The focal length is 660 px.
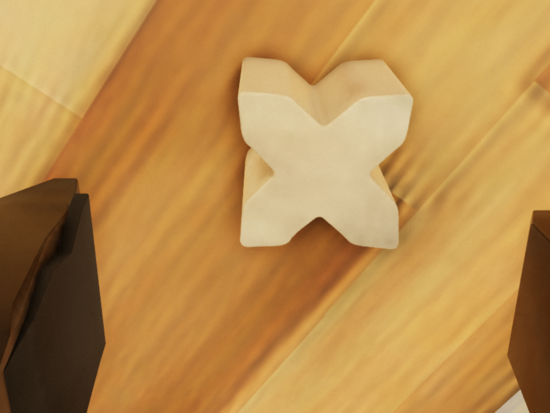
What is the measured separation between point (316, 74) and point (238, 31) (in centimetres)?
1.5

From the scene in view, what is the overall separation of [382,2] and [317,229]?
43 millimetres

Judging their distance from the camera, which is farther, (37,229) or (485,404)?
(485,404)

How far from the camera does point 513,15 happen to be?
0.370 ft

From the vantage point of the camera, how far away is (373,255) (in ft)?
0.431

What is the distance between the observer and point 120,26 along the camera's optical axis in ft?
0.369

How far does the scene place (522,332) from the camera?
0.262ft

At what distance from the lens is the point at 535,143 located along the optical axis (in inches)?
4.81

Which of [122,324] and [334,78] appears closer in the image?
[334,78]

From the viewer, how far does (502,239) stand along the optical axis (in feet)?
0.427

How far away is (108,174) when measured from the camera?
12.3 centimetres

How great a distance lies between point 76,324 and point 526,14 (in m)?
0.089

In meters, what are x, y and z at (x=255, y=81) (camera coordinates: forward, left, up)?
(0.098, 0.003, 0.019)

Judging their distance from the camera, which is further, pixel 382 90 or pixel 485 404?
pixel 485 404

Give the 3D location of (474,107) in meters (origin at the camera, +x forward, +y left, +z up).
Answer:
(0.119, -0.036, 0.018)

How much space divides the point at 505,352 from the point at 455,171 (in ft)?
0.143

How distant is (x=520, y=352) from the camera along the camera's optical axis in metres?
0.081
